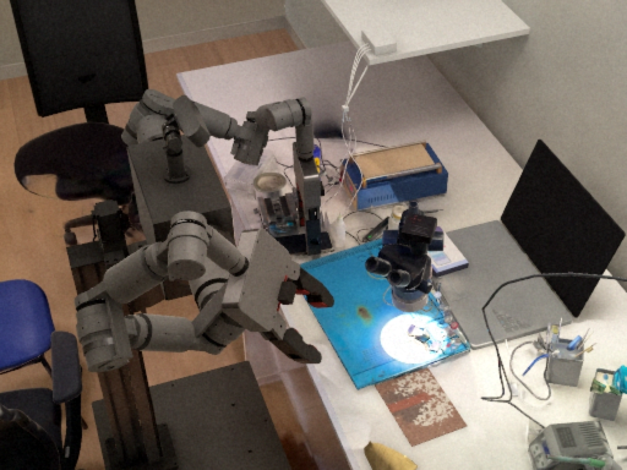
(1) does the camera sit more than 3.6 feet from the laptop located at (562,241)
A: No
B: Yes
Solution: B
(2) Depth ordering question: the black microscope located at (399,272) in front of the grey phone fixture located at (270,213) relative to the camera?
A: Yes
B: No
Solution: A
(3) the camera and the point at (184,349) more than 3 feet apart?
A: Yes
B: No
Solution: A
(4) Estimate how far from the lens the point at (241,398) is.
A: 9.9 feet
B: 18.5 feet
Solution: A
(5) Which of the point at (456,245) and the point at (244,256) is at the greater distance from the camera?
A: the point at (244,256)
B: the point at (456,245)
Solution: B
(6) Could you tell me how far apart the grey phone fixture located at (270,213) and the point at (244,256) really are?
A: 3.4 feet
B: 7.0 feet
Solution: A
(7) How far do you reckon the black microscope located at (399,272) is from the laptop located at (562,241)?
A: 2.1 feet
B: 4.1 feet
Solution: A
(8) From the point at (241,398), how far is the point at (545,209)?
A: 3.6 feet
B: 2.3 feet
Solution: A
